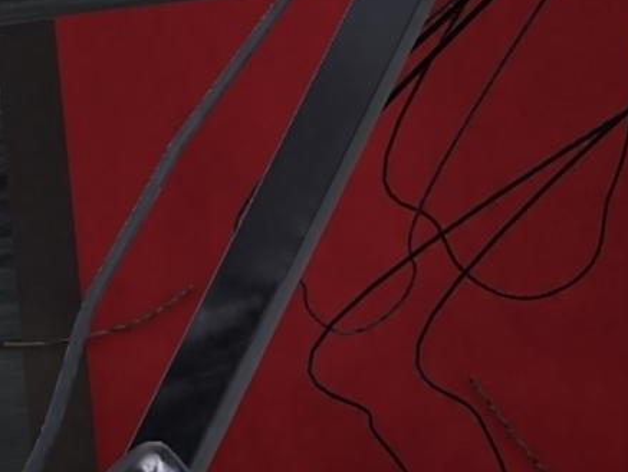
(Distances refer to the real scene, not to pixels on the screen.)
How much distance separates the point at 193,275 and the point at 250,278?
119.5 centimetres

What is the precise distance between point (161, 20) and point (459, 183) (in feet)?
0.917

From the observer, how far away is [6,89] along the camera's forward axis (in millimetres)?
2005

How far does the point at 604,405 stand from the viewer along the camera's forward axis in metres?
1.895

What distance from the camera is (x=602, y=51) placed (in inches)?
79.33

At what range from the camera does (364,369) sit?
6.257 feet

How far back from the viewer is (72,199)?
1.965 m

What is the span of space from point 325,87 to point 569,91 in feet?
4.105

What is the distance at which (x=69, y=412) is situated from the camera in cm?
189.5

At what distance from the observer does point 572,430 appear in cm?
188.7

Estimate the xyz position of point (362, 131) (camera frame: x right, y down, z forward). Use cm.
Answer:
(1.5, -3.2, 77.3)

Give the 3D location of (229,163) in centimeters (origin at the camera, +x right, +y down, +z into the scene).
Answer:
(-6.7, -5.7, 197.7)

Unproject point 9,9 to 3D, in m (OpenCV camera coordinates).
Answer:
(-0.250, -0.186, 2.034)

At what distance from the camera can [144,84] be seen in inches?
78.94

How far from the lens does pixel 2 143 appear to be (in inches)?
78.15
